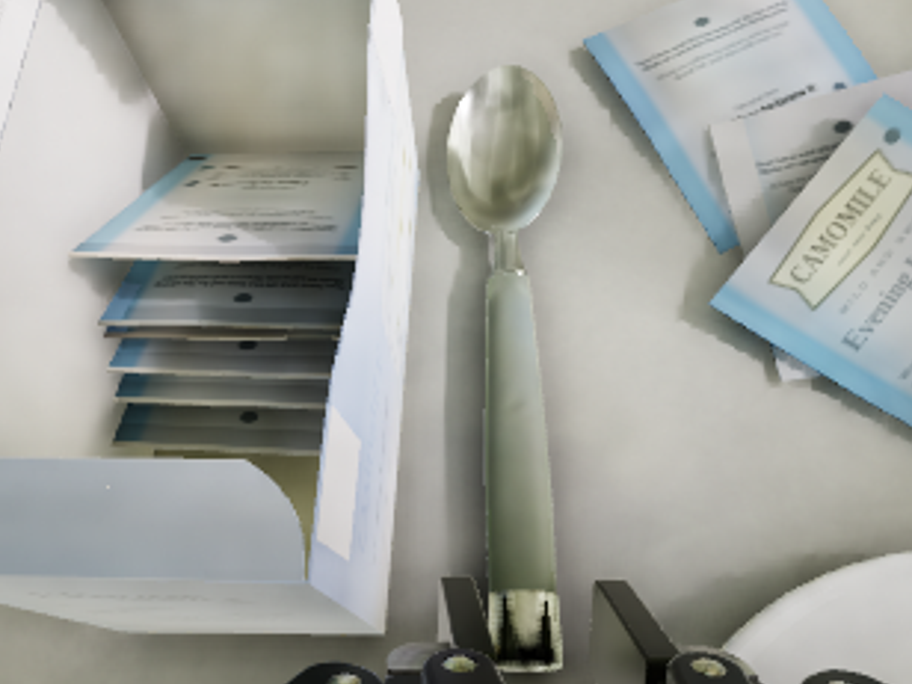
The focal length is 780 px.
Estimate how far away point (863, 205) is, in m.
0.195
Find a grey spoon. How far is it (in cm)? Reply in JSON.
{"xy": [504, 125], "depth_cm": 22.2}
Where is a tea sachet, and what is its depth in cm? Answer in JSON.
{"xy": [762, 39], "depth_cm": 22.0}
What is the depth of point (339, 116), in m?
0.201
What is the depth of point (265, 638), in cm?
18.9
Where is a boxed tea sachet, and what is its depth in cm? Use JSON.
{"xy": [265, 220], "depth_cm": 16.6}
